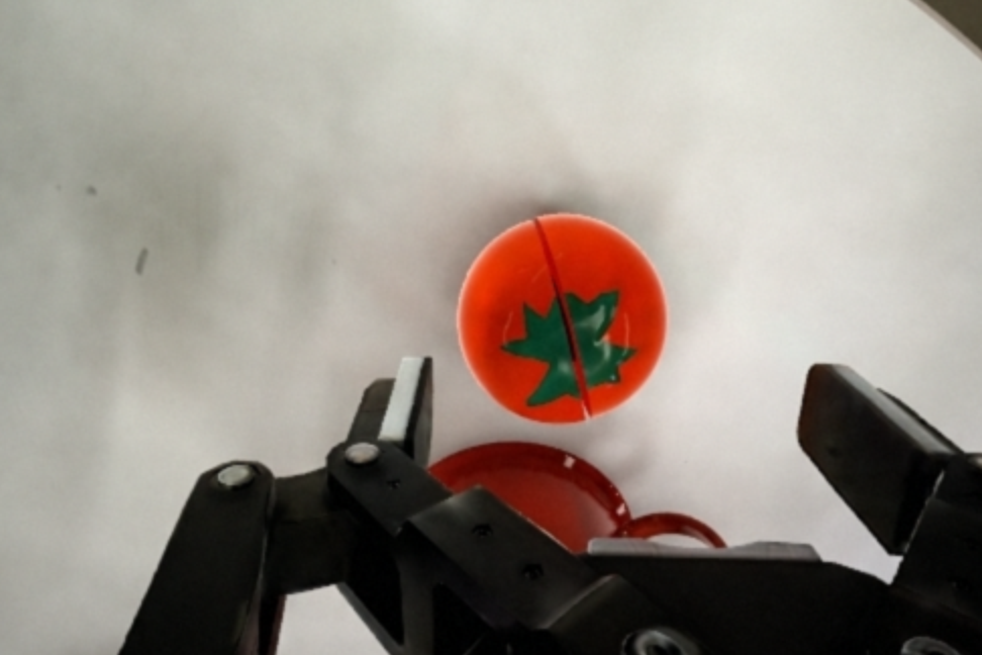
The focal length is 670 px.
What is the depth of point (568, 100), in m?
0.195
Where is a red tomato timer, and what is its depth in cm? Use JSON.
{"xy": [603, 318], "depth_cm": 17.0}
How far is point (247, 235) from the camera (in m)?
0.209
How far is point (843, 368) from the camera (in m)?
0.143
